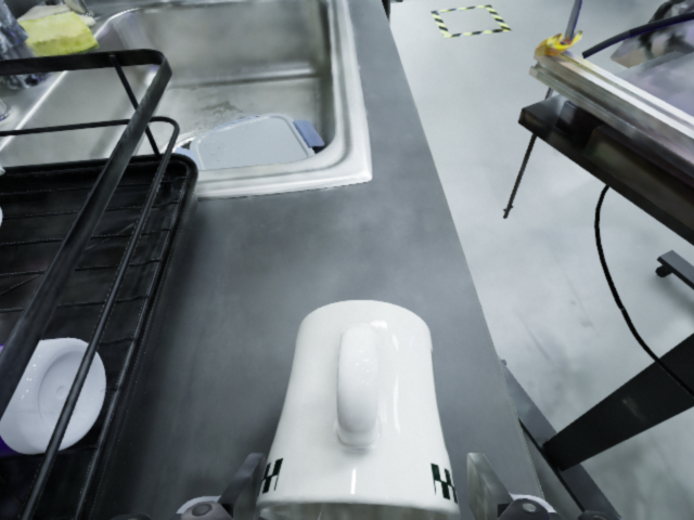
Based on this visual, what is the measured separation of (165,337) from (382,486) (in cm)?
19.6

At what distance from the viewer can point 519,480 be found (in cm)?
19.5

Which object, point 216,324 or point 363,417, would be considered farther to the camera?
point 216,324

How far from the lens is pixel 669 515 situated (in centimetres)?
84.7

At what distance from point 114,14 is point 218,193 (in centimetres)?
54.8

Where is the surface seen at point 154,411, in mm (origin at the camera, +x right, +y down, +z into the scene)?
(-116, 91, 237)

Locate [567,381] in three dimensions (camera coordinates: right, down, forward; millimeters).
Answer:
(633, 350, 1056)

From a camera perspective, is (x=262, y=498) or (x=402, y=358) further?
(x=402, y=358)

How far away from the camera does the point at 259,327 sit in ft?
0.874

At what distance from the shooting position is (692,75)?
1.202 feet

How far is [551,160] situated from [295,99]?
1.394 m

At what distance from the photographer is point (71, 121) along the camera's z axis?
1.786ft

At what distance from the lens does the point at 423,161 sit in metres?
0.364

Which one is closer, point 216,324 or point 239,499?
point 239,499

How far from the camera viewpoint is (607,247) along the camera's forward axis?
4.377 feet

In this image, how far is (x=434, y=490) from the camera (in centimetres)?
13.7

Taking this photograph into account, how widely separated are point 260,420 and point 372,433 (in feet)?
0.386
